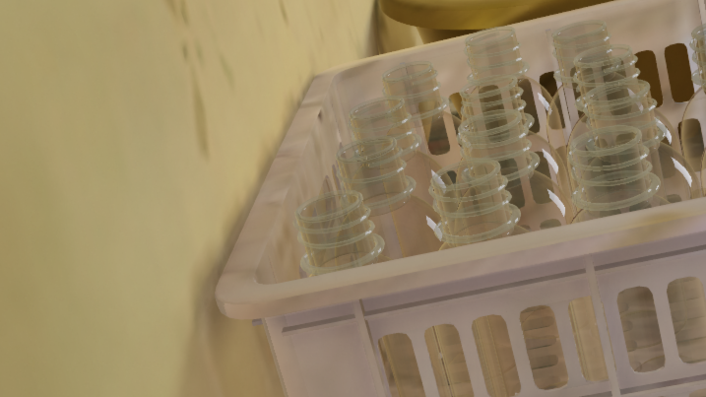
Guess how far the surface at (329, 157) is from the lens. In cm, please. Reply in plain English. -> 67.4cm.
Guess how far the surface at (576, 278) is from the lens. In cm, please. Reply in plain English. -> 45.6cm.
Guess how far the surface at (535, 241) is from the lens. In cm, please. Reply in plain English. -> 44.7cm.
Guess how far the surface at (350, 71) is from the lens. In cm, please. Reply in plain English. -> 74.3cm.
